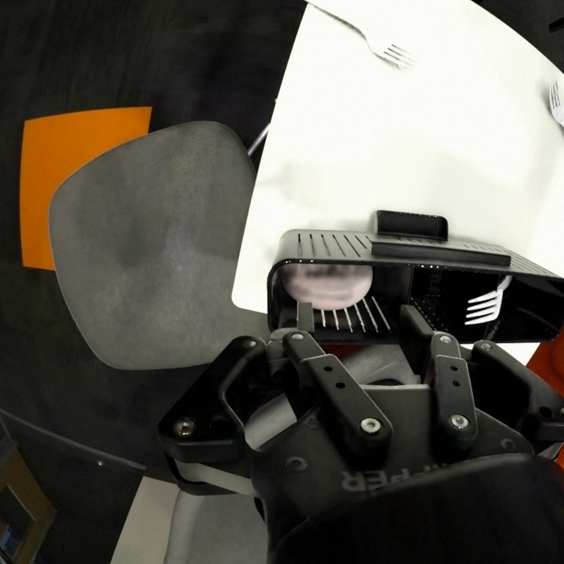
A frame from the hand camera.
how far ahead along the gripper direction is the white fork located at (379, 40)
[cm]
14.6 centimetres
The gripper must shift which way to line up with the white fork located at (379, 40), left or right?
Right
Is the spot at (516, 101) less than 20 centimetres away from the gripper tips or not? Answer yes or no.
No
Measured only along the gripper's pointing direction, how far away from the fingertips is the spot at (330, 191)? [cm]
14.6 centimetres
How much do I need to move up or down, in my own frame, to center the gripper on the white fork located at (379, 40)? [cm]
22.2 centimetres up
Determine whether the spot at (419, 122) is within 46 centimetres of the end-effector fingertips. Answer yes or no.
Yes
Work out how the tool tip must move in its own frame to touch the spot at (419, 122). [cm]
8.4 centimetres right, 13.8 centimetres up, 14.8 centimetres forward
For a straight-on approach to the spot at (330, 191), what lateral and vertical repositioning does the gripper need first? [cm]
0.2 centimetres left, 6.1 centimetres up
